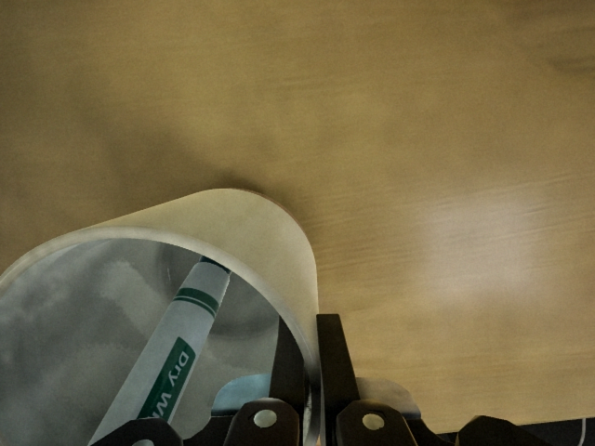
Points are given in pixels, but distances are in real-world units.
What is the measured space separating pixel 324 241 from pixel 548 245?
13.6cm

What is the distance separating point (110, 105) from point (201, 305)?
131 millimetres

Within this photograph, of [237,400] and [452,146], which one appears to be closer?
[237,400]

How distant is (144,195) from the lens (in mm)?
187

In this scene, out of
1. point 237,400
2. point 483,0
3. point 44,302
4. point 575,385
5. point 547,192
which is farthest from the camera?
point 575,385

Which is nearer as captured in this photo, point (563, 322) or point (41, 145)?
point (41, 145)

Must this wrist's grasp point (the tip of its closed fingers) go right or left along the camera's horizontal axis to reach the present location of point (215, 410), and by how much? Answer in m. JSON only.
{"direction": "left", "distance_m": 0.020}

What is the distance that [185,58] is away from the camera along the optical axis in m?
0.170

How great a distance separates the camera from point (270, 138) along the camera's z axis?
0.589ft

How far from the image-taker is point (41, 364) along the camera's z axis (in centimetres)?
9.4

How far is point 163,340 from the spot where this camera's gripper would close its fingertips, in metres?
0.047

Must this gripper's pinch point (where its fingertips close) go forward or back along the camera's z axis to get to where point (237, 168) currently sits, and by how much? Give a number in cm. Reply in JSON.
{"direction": "forward", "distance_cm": 8.2}

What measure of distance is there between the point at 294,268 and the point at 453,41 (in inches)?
6.11

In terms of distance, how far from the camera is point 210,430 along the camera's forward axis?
59 millimetres

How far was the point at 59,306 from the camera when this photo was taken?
0.322 feet

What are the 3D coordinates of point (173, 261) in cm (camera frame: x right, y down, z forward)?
(-6.5, 2.0, 16.8)

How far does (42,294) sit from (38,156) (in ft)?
0.440

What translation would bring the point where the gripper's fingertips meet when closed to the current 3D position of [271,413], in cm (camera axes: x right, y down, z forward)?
(-0.8, -0.5, -4.5)

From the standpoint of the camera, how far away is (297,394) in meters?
0.064

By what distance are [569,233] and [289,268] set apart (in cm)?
19.4

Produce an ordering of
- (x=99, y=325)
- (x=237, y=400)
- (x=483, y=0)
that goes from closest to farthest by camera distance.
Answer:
1. (x=237, y=400)
2. (x=99, y=325)
3. (x=483, y=0)

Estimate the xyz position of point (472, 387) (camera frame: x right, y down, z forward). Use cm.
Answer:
(11.8, 11.1, 21.6)

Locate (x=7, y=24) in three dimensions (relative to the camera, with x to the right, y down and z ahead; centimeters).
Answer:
(-15.1, -10.3, 16.7)

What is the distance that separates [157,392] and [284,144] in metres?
0.132

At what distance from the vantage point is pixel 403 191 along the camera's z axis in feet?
0.612

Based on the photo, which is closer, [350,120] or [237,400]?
[237,400]

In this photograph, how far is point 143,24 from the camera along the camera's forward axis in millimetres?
167
